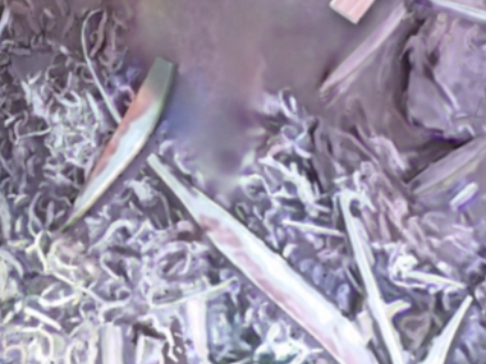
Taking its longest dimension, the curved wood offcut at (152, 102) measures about 14 centimeters.
